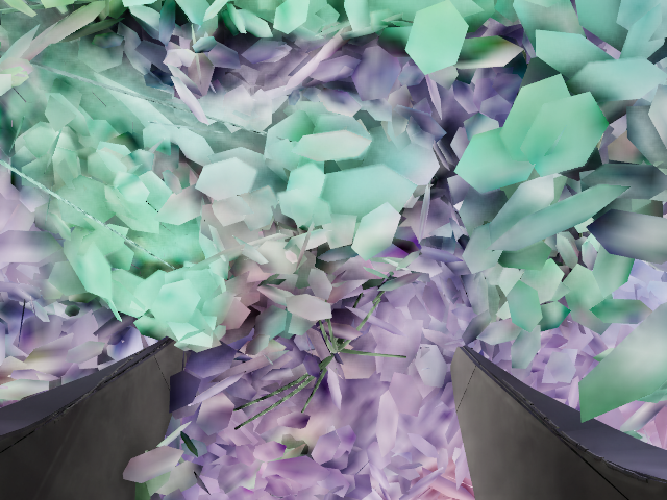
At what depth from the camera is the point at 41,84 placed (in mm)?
135

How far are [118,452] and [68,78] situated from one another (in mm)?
98

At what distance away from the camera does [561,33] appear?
73 millimetres

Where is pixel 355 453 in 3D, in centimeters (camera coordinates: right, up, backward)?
(0.8, -7.1, -17.2)

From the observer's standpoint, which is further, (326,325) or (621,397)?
(326,325)

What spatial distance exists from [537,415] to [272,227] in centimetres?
8.4

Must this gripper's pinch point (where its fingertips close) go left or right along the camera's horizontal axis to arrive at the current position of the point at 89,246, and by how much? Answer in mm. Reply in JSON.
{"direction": "left", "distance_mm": 60}

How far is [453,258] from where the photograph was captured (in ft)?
0.50

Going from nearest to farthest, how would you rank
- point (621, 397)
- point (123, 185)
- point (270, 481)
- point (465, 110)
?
1. point (621, 397)
2. point (123, 185)
3. point (465, 110)
4. point (270, 481)

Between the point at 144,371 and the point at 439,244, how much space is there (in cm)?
9.1

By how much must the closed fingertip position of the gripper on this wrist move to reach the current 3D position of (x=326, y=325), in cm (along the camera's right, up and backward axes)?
(0.3, 0.2, -0.9)

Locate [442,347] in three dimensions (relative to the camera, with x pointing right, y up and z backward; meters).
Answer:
(0.037, -0.033, -0.167)

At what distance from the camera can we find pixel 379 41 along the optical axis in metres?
0.13

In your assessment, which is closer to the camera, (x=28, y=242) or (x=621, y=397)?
(x=621, y=397)

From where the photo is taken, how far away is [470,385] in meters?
0.13

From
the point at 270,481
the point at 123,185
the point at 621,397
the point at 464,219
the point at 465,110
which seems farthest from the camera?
the point at 270,481

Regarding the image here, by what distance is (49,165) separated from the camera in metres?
0.13

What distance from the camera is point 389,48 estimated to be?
127 mm

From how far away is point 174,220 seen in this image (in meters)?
0.13

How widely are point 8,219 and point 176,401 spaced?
0.07 m

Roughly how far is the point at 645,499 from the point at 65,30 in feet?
0.47

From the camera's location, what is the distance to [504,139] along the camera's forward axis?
69 mm

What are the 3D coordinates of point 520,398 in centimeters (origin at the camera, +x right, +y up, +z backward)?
(3.7, -3.0, -9.9)

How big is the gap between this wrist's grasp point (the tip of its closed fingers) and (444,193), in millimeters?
58

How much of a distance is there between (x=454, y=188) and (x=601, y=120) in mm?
66

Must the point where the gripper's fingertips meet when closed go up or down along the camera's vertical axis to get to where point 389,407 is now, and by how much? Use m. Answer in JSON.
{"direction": "down", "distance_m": 0.024}

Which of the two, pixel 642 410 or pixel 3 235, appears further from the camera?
pixel 642 410
